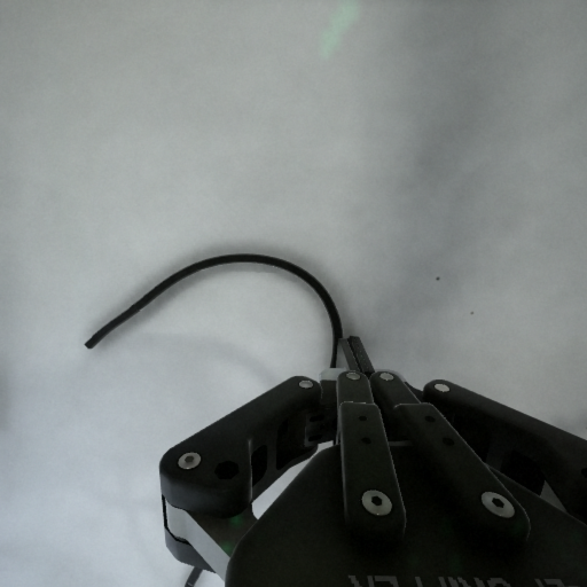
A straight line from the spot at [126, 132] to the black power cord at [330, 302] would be 5 inches long.
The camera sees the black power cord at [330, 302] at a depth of 6 inches.
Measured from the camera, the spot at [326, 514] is 3 inches away.
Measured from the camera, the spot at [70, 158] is 6 inches away.
